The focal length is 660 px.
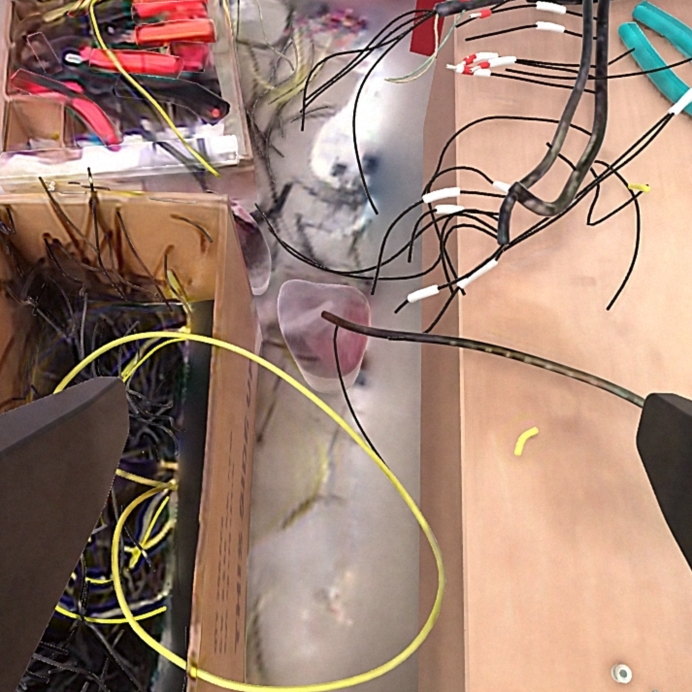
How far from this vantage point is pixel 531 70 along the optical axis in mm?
517

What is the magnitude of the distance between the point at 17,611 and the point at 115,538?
38.4 centimetres

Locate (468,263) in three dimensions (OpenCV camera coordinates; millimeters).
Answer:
(82, -55, 438)

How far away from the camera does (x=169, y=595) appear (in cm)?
48.7

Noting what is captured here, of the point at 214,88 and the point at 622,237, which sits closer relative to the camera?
the point at 622,237

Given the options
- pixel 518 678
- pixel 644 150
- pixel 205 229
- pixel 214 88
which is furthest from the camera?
pixel 214 88

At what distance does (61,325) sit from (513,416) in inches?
16.29

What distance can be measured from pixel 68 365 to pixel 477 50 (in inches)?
17.08

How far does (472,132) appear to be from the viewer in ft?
1.60

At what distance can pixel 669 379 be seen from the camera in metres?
0.41

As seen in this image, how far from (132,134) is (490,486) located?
0.60 metres

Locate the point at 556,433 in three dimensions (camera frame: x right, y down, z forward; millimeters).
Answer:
(125, 52, 389)

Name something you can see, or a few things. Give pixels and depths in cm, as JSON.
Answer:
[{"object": "teal handled pliers", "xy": [672, 34], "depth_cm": 52.7}, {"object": "black wire harness", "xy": [332, 317], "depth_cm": 43.7}]

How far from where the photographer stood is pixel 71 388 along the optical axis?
0.326ft

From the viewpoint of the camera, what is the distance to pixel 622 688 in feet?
1.09

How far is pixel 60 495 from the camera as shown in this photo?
88 millimetres

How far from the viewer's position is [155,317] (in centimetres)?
61.3

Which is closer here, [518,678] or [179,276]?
[518,678]
